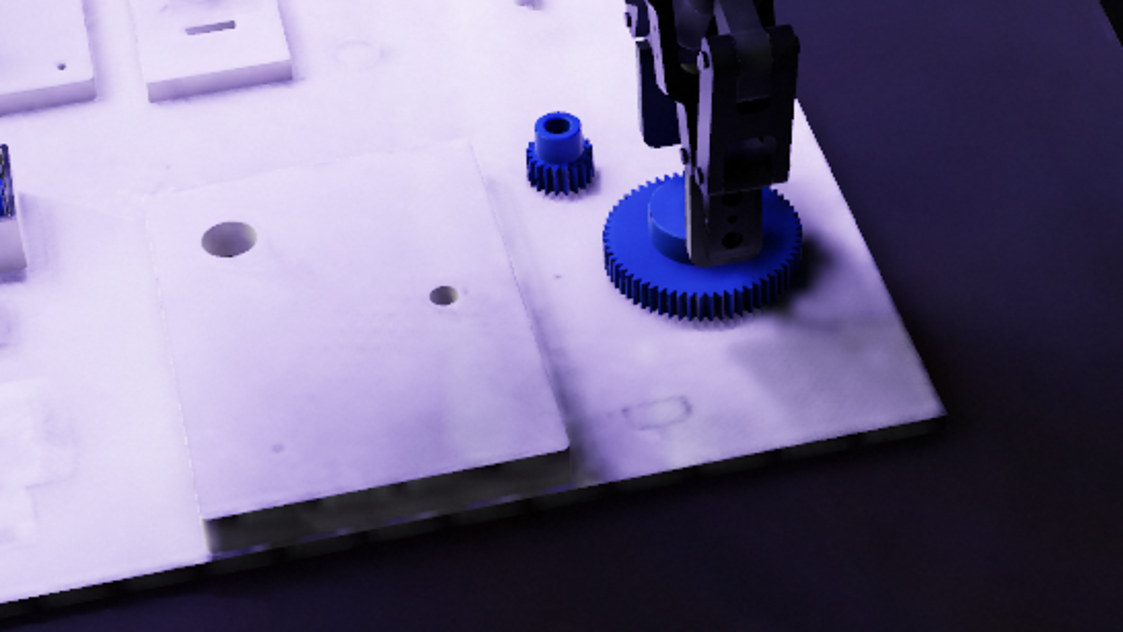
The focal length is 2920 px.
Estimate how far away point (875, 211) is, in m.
0.947
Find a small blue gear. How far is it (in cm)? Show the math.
Location: (568, 161)
Opposite edges: (560, 111), (560, 190)
Span in the image = 190 − 111 = 79 px
True span ≈ 2.6 cm
Depth = focal length × true span ÷ span in the image = 2920 × 2.6 ÷ 79 = 96.1 cm
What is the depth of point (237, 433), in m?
0.838
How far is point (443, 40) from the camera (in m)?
1.009
